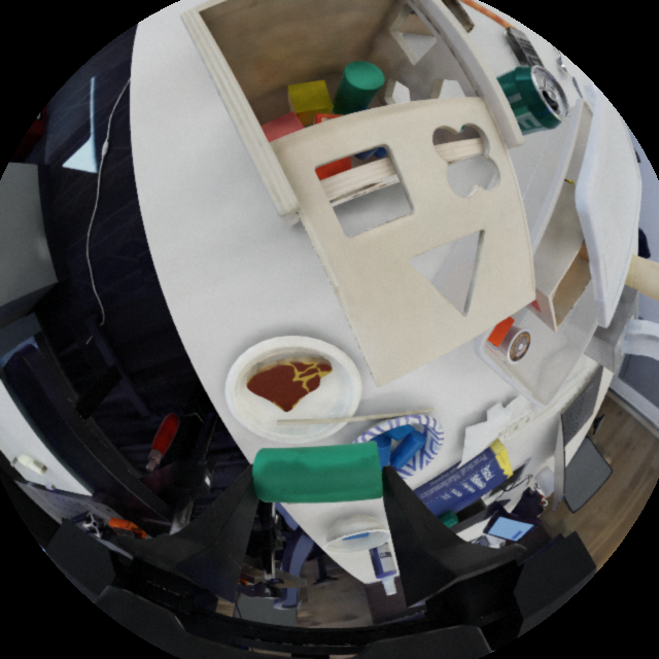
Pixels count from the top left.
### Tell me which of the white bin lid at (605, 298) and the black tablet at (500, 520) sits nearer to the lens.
the white bin lid

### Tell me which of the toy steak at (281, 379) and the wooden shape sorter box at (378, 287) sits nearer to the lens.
the wooden shape sorter box

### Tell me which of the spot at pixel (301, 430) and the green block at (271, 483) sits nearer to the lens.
the green block at (271, 483)

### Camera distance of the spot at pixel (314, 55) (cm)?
10.8 cm

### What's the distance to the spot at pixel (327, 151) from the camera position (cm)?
8.4 cm

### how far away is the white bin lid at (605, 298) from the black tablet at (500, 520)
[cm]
82.3 cm

